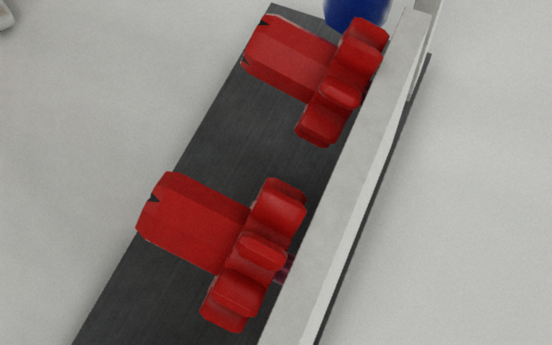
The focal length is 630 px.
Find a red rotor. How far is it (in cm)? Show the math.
Location: (269, 48)
Opposite edges: (250, 36), (362, 93)
Apparent size = sqrt((362 - 250)**2 + (93 - 36)**2) = 126 px
Actual size ~ 4.2 cm
Distance from the camera = focal length * actual size / apparent size = 630 * 4.2 / 126 = 21.0 cm
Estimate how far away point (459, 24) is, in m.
0.353
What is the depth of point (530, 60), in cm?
34.1
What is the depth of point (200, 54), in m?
0.341
